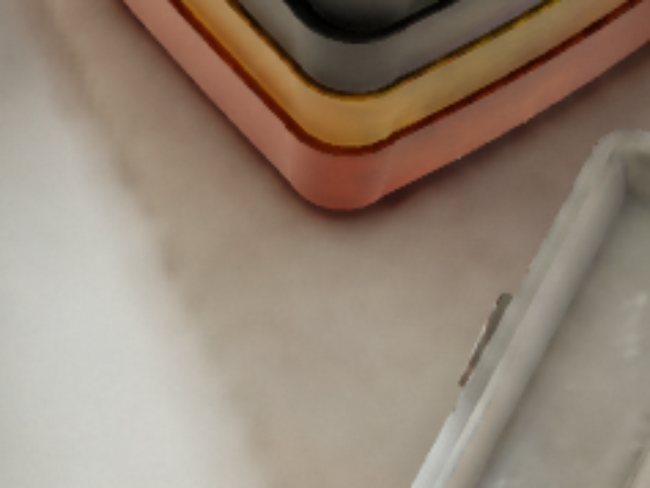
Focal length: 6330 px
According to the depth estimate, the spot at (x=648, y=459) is 5.8 ft from the camera.
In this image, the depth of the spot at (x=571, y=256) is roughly 5.9 ft.
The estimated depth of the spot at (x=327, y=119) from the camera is 6.1 ft.
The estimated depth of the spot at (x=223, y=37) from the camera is 6.2 ft.
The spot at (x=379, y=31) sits 6.0 ft from the camera.
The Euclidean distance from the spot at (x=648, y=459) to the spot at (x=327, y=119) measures 0.6 ft.
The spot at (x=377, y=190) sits 6.3 ft from the camera.
